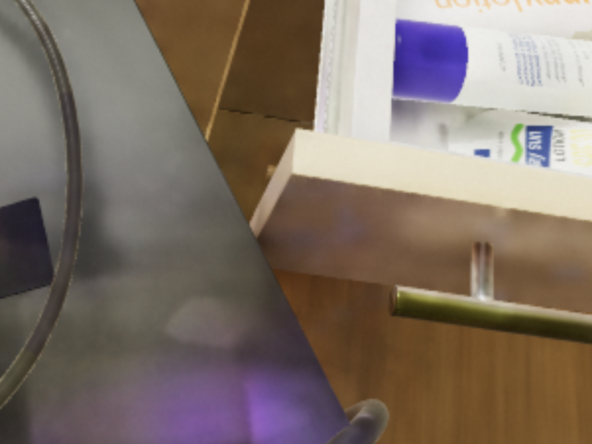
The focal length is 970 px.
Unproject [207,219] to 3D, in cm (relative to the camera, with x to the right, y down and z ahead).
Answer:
(-3.7, -0.2, 40.8)

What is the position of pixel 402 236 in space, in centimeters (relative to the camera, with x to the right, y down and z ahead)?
(4.3, 0.6, 39.2)

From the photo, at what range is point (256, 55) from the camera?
69.9 centimetres

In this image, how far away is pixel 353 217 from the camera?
0.375m

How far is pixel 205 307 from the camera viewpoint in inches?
15.57

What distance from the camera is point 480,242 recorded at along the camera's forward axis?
38.9 centimetres

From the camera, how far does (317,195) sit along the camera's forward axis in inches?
14.07

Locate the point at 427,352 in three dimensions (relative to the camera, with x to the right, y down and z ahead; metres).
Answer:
(0.159, 0.156, 1.167)

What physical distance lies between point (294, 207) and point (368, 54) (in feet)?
0.250

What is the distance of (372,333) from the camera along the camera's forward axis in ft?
3.809

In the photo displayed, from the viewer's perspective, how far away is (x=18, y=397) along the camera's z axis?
37.0 centimetres

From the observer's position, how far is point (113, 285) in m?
0.391

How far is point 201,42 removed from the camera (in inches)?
26.97
